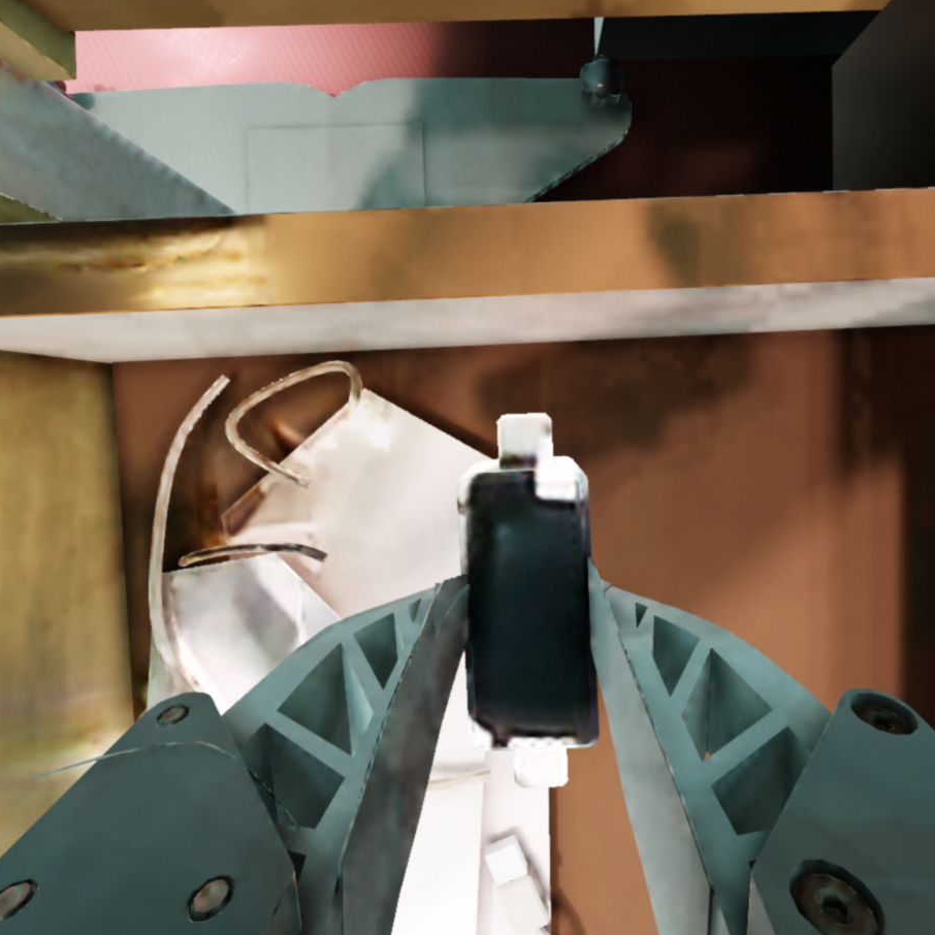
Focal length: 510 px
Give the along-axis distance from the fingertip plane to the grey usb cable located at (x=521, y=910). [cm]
3.4 centimeters

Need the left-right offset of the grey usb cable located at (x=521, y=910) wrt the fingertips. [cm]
left: 0.2 centimeters

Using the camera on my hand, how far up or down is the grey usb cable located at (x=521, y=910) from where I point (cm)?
down: 15.3 centimeters

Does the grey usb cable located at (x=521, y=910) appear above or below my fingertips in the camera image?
below

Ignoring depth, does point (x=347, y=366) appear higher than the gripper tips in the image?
yes

